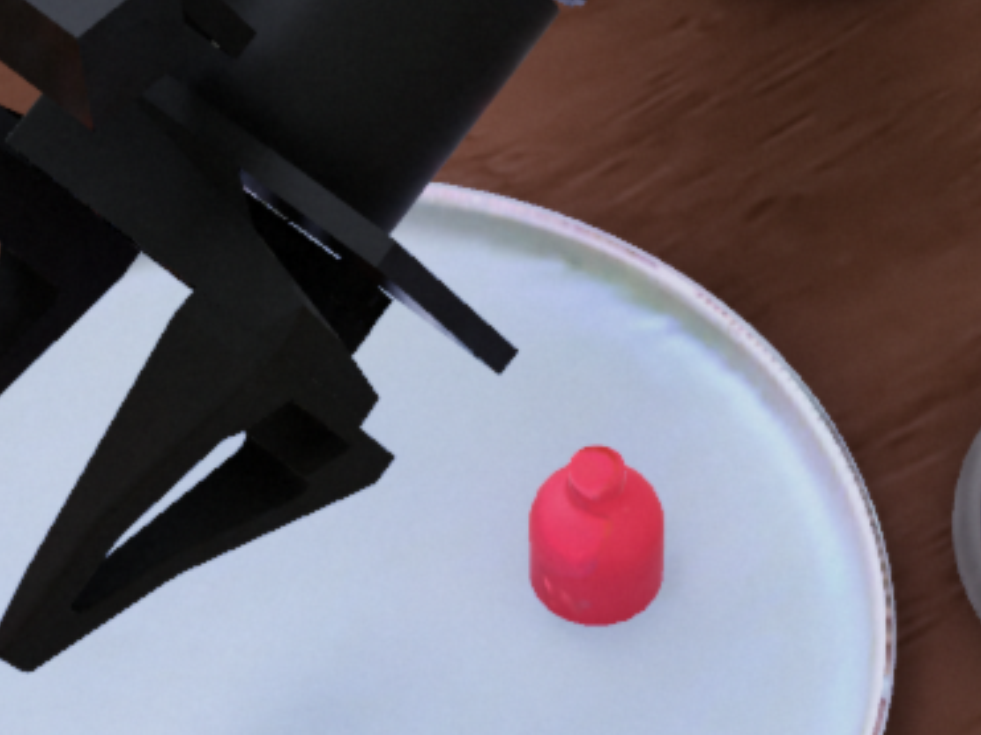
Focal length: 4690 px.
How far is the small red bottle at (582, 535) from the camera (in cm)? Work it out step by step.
Actual size ≈ 2.8 cm
Edges: (528, 535), (663, 535)
Size in pixels = 663 - 528 = 135 px
Depth = focal length · actual size / size in pixels = 4690 · 2.8 / 135 = 97.3 cm
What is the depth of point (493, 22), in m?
0.837
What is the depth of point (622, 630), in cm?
97.3
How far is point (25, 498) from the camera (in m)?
1.003
